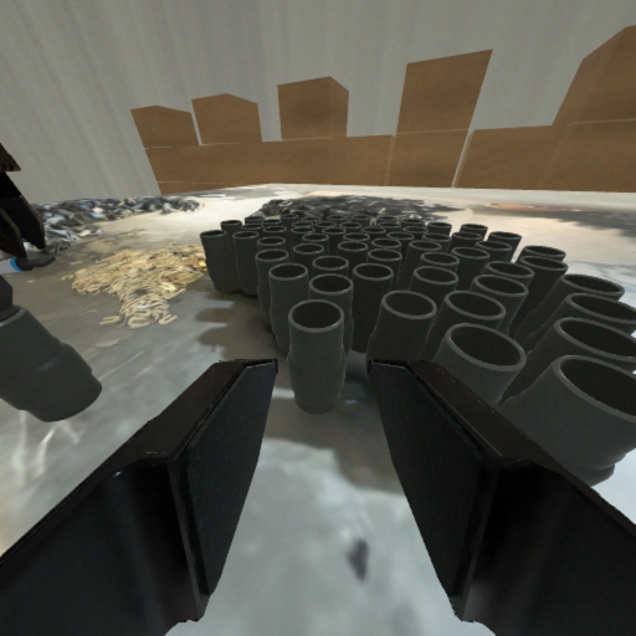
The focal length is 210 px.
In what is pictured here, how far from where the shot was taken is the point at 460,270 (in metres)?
0.134

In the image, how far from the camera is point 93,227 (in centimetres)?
37.0

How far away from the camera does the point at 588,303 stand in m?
0.091

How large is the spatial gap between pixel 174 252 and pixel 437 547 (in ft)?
1.070

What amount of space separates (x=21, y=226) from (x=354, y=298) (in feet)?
1.250

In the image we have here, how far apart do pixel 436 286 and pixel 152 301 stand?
0.207m

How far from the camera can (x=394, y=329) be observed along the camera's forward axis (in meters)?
0.083

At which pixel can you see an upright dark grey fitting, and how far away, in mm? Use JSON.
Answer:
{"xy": [226, 271], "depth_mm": 187}

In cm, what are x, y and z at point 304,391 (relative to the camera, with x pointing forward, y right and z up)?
(8.8, -0.5, -3.1)

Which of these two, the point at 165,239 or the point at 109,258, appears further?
the point at 165,239

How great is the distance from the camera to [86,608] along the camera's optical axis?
0.79 inches

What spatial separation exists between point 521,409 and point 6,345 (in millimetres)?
177

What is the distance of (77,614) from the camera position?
1.9 centimetres

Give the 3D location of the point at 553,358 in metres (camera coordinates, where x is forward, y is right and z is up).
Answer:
(0.072, 0.080, -0.014)

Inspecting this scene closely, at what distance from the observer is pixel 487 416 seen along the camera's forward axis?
0.102ft

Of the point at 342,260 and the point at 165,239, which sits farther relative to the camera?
the point at 165,239

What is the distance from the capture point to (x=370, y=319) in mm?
115
